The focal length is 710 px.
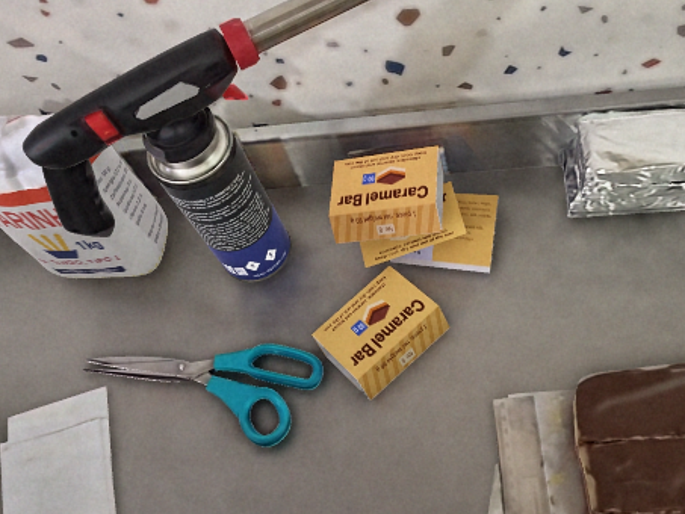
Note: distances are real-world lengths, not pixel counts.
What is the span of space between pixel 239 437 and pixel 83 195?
0.234 meters

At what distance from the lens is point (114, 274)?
68.9 centimetres

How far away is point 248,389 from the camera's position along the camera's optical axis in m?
0.614

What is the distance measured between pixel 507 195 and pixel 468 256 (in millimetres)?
79

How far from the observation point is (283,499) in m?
0.574

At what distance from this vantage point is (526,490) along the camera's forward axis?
53.5 centimetres

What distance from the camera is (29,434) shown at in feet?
2.120

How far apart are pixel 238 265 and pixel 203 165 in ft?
0.441

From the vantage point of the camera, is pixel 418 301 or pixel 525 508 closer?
pixel 525 508

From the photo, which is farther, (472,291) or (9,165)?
(472,291)

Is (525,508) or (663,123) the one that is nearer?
(525,508)

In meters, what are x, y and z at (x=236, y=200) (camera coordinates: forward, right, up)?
(0.573, -0.084, 0.045)

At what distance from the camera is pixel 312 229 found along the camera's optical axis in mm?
692

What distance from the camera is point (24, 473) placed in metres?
0.627

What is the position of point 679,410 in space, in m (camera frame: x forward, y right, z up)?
(0.517, 0.252, -0.115)

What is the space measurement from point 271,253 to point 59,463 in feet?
0.839

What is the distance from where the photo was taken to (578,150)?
62.6cm
